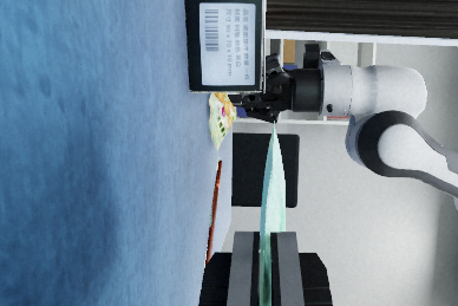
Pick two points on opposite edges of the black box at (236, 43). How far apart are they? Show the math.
Actual size ≈ 8.4 cm
Edge pixels: (186, 45), (265, 43)
Apparent size = √((265 - 186)² + (45 - 43)²) = 79 px
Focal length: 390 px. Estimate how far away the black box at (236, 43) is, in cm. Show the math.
Depth = focal length × actual size / apparent size = 390 × 8.4 / 79 = 41.5 cm
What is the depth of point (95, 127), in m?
0.202
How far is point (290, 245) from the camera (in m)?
0.098
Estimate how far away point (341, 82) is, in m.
0.643
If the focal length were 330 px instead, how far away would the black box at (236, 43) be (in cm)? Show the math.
Depth = focal length × actual size / apparent size = 330 × 8.4 / 79 = 35.1 cm
